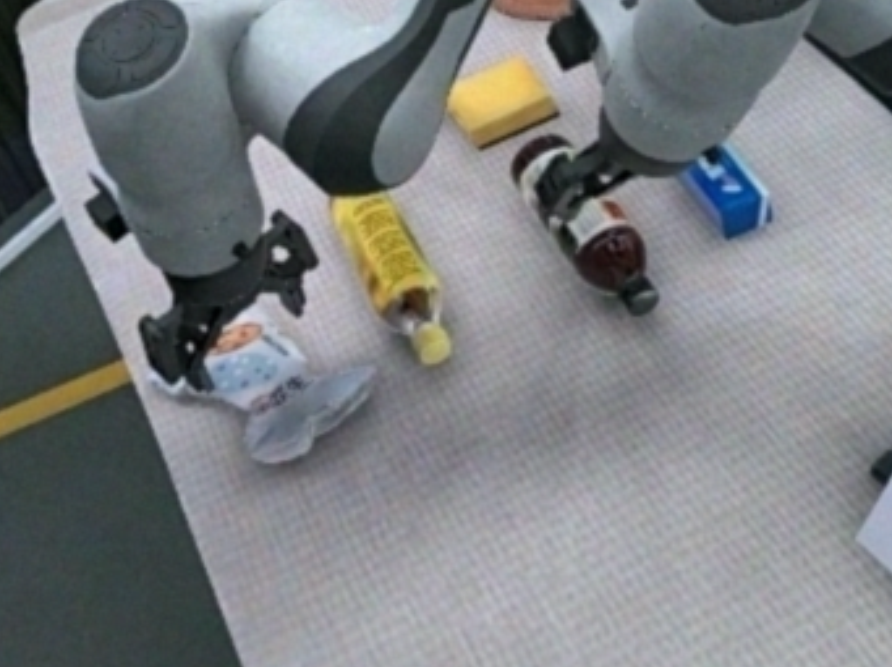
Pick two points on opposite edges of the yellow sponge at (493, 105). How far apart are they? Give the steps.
True size ≈ 9.2 cm
Opposite edges: (457, 122), (543, 83)
Size in pixels = √((543 - 457)² + (122 - 83)²) = 94 px
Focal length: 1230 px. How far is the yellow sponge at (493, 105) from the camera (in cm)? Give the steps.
Depth = focal length · true size / size in pixels = 1230 · 9.2 / 94 = 120.4 cm
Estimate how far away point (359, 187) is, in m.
0.728
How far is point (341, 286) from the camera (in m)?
1.090
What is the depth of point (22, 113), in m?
2.084
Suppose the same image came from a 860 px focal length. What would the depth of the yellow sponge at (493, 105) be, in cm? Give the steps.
Depth = focal length · true size / size in pixels = 860 · 9.2 / 94 = 84.2 cm
